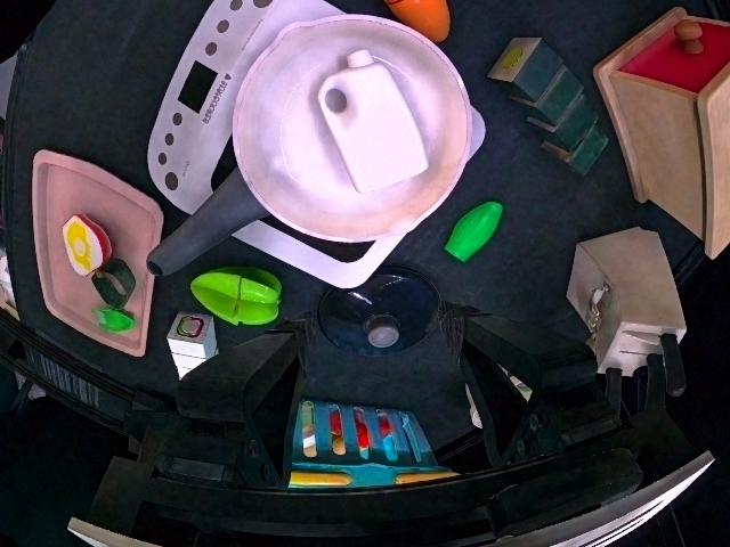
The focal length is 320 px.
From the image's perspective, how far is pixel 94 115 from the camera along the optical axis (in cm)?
16.4

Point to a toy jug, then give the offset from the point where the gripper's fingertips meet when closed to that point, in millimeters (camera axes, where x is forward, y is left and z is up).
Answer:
[379,119], offset (-10, -1, 90)

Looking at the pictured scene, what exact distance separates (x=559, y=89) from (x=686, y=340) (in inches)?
15.43

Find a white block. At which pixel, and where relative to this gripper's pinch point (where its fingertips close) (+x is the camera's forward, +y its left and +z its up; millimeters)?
(192, 335), offset (116, 164, -39)

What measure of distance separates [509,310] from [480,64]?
0.24 m

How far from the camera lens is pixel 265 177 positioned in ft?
0.54

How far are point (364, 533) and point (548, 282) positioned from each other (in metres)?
0.31

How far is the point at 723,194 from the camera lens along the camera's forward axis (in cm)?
11.7

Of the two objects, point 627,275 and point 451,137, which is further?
point 627,275

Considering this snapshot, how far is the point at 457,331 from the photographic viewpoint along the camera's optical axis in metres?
0.12

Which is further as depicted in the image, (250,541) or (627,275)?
(627,275)

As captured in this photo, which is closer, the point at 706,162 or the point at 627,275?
the point at 706,162

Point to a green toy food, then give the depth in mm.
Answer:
[253, 291], 234 mm

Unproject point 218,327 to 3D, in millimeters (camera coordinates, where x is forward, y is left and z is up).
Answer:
(302, 148, -55)

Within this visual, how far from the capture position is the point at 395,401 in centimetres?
40.7

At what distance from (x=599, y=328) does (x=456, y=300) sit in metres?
0.15

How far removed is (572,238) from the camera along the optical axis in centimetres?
26.8

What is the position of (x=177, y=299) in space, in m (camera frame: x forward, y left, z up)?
(0.276, 0.181, -0.025)

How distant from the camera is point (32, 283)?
245 millimetres

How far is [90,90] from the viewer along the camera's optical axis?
15.2cm
